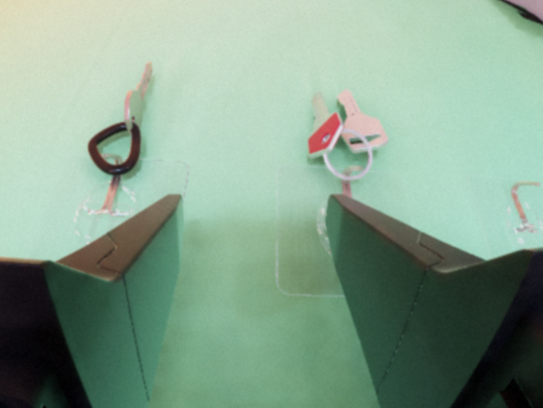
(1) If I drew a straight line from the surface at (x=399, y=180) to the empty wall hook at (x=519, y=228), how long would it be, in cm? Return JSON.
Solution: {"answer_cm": 6.2}
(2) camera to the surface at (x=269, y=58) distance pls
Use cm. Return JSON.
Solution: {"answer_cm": 21.4}
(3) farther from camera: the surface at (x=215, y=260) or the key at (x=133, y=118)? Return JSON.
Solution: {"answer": "key at (x=133, y=118)"}
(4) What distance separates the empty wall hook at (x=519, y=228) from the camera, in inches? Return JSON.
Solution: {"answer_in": 6.0}
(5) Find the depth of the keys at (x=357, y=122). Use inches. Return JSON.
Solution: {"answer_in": 6.7}
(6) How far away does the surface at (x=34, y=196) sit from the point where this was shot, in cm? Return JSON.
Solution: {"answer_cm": 14.0}
